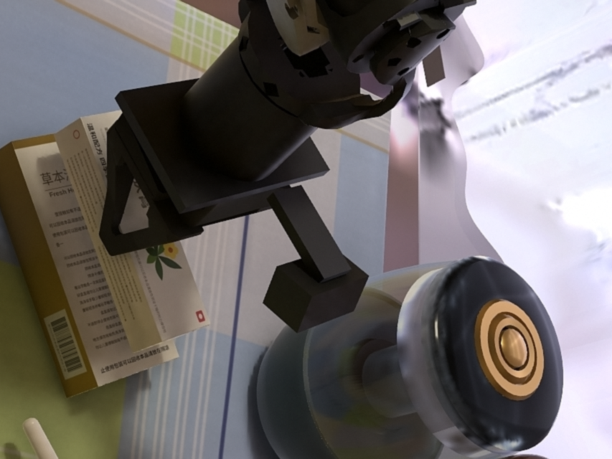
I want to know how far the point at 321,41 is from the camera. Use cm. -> I'd estimate 54.9 cm.
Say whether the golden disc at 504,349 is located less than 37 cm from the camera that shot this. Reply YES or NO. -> NO
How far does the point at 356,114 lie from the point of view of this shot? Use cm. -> Approximately 58.4 cm.
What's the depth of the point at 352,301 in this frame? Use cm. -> It's roughly 62.7 cm from the lens.
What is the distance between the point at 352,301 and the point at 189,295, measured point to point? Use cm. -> About 11.1 cm, straight-line.
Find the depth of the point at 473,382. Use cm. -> 70.2 cm or so.
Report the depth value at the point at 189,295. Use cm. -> The camera is 69.8 cm from the point at 189,295.
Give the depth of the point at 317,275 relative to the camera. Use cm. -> 60.4 cm from the camera.
